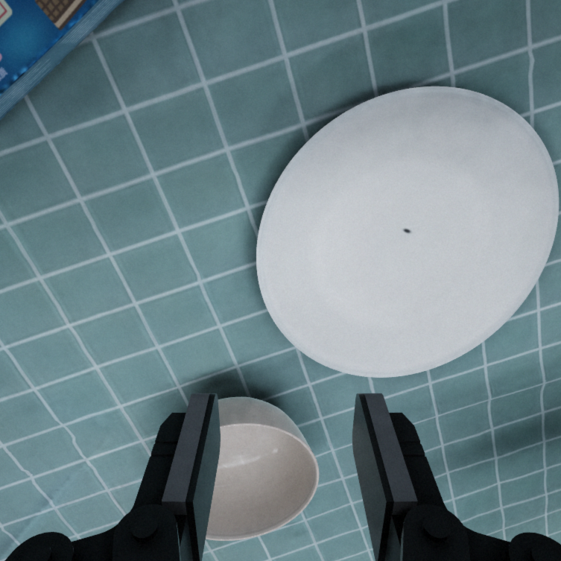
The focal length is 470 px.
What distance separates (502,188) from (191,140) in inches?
7.98

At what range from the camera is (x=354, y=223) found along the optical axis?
1.021 ft

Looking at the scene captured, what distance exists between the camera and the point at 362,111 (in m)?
0.269

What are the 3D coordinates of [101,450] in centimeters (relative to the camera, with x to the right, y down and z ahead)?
(-14.2, 13.5, 37.6)

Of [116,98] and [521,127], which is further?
[521,127]

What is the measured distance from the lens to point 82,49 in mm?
250

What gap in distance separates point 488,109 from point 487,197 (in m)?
0.060

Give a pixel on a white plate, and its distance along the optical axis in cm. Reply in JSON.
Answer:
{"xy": [367, 204], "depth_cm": 30.7}

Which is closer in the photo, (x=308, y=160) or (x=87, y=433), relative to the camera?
(x=308, y=160)

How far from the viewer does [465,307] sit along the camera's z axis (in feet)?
1.149

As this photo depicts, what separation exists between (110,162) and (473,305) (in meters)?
0.269

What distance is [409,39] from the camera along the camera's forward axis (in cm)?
27.1

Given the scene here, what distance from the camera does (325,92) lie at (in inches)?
10.93

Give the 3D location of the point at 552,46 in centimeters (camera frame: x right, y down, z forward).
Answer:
(16.3, -14.0, 28.3)

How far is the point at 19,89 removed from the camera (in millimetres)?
232

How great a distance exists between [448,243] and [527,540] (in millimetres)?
260

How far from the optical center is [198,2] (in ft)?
0.814

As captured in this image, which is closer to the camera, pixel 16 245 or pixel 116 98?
pixel 116 98
